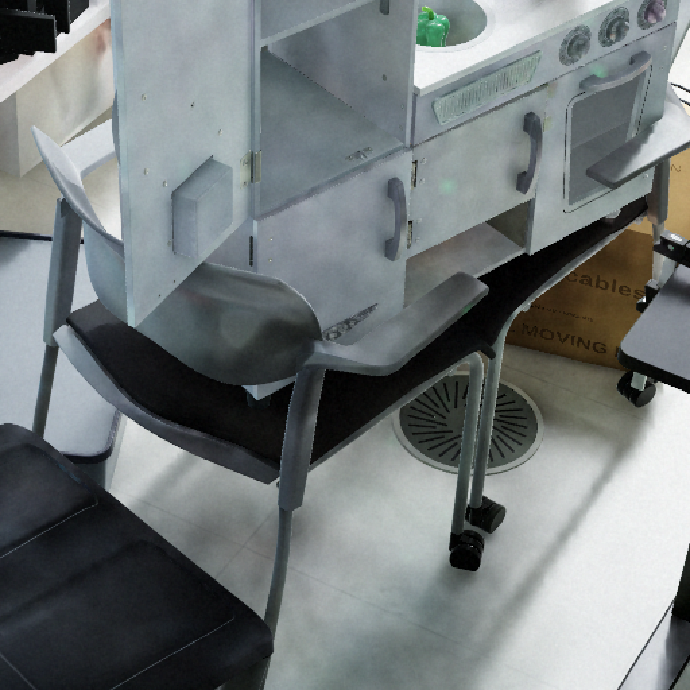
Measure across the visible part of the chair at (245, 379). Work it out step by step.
True size ≈ 63.5 cm
Edge pixels: (40, 380), (483, 378)
Size in pixels = √((483 - 40)² + (380 - 378)²) = 443 px
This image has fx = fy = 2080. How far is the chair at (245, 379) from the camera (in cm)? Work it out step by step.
Depth = focal length · true size / size in pixels = 2080 · 63.5 / 443 = 298.1 cm
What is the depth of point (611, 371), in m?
3.554
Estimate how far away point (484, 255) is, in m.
2.951
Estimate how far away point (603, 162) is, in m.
2.899
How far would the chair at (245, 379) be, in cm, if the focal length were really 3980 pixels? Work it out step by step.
Depth = focal length · true size / size in pixels = 3980 · 63.5 / 443 = 570.5 cm
